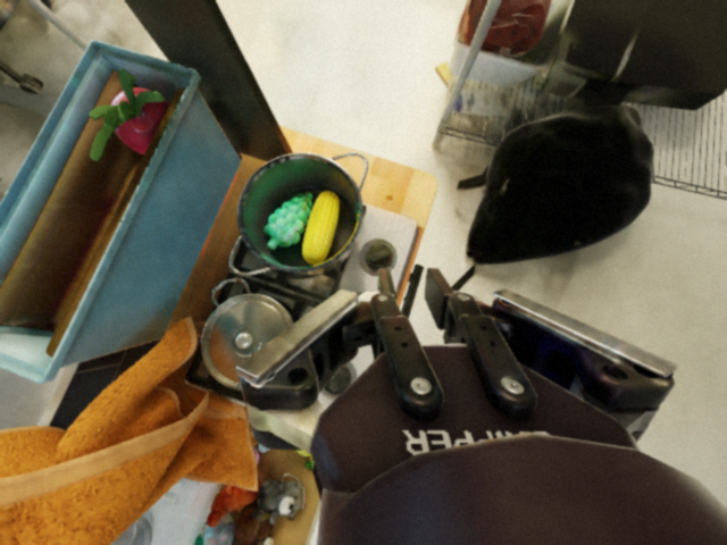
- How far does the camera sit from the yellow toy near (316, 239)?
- 30.6 centimetres
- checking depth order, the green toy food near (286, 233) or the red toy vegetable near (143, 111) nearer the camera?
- the red toy vegetable
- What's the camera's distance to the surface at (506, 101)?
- 93.0 centimetres
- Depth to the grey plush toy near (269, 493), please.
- 38.4 centimetres
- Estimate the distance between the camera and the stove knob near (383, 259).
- 34.4 centimetres
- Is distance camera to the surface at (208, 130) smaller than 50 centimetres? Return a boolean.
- true
